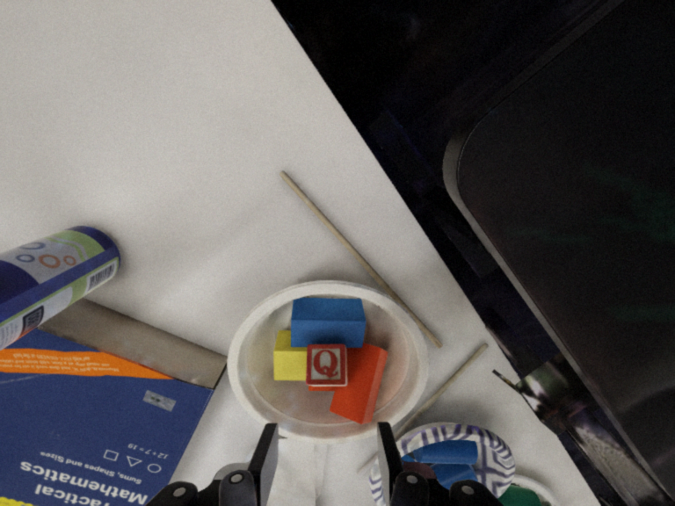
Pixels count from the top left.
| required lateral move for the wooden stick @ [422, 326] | right |
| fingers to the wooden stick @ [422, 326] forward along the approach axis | 128 mm |
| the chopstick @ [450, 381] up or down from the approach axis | down |
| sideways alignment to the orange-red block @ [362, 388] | 25 mm to the right |
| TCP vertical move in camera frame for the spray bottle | up |
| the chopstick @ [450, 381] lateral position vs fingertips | 120 mm to the right |
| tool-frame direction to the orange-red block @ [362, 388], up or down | down |
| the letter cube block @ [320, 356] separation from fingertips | 79 mm |
